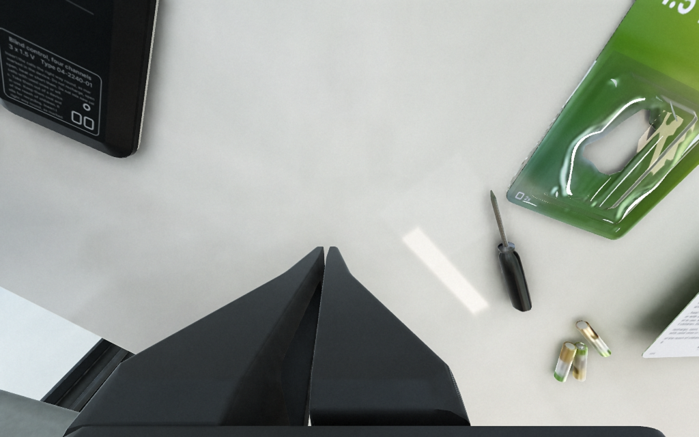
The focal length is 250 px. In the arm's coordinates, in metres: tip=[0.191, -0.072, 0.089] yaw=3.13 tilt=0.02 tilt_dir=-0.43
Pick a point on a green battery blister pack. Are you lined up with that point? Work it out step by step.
Green battery blister pack: pixel (665, 26)
Spot straight below the gripper: (334, 215)
Error right in the image ≈ 0.136 m
Error up in the image ≈ 0.087 m
Image right, in the arm's axes = (cos(yaw), sin(yaw)) = (cos(3.13), sin(3.13)) = (-1.000, 0.012)
Image up, in the arm's axes = (-sin(yaw), cos(yaw)) = (-0.012, -1.000)
Move = error right * image right + error up * image up = 0.136 * (-1.000, 0.012) + 0.087 * (-0.012, -1.000) = (-0.137, -0.085) m
New position = tip + move = (0.191, -0.072) + (-0.137, -0.085) = (0.054, -0.157) m
Length of the move = sqrt((-0.137)^2 + (-0.085)^2) = 0.161 m
Lined up (within 0.02 m)? 0.161 >= 0.02, so no
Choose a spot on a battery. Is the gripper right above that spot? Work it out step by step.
Battery: pixel (591, 337)
Spot straight below the gripper: (334, 215)
Error right in the image ≈ 0.180 m
Error up in the image ≈ -0.091 m
Image right, in the arm's axes = (cos(yaw), sin(yaw)) = (cos(3.13), sin(3.13)) = (-1.000, 0.012)
Image up, in the arm's axes = (-sin(yaw), cos(yaw)) = (-0.012, -1.000)
Move = error right * image right + error up * image up = 0.180 * (-1.000, 0.012) + (-0.091) * (-0.012, -1.000) = (-0.179, 0.093) m
New position = tip + move = (0.191, -0.072) + (-0.179, 0.093) = (0.012, 0.021) m
Length of the move = sqrt((-0.179)^2 + 0.093^2) = 0.202 m
Lined up (within 0.02 m)? 0.202 >= 0.02, so no
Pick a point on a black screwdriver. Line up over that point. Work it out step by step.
Black screwdriver: pixel (510, 278)
Spot straight below the gripper: (334, 215)
Error right in the image ≈ 0.107 m
Error up in the image ≈ -0.039 m
Image right, in the arm's axes = (cos(yaw), sin(yaw)) = (cos(3.13), sin(3.13)) = (-1.000, 0.012)
Image up, in the arm's axes = (-sin(yaw), cos(yaw)) = (-0.012, -1.000)
Move = error right * image right + error up * image up = 0.107 * (-1.000, 0.012) + (-0.039) * (-0.012, -1.000) = (-0.107, 0.040) m
New position = tip + move = (0.191, -0.072) + (-0.107, 0.040) = (0.084, -0.032) m
Length of the move = sqrt((-0.107)^2 + 0.040^2) = 0.114 m
Lined up before moving (within 0.02 m)? 0.114 >= 0.02, so no
